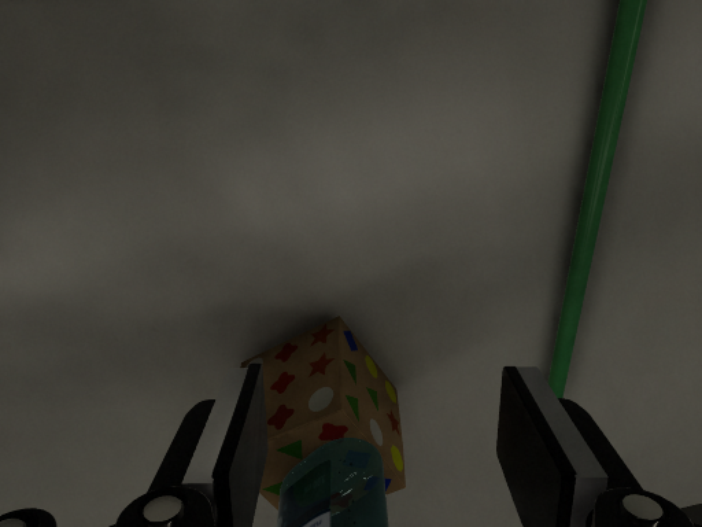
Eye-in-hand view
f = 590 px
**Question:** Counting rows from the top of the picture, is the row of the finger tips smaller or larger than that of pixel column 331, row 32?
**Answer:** Larger.

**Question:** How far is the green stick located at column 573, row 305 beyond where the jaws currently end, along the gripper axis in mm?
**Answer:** 117 mm.

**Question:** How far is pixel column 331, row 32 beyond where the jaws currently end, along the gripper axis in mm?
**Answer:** 91 mm.

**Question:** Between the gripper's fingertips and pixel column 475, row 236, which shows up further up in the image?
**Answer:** Pixel column 475, row 236.

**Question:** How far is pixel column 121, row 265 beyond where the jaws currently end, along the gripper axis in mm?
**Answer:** 114 mm.

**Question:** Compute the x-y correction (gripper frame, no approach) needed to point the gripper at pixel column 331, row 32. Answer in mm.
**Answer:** Left 14 mm, up 80 mm.

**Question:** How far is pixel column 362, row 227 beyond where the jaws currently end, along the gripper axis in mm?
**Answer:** 112 mm.

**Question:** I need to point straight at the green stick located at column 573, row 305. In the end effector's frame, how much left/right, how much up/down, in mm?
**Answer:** Right 86 mm, down 25 mm.

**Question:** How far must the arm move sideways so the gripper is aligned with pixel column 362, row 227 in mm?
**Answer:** Left 3 mm.

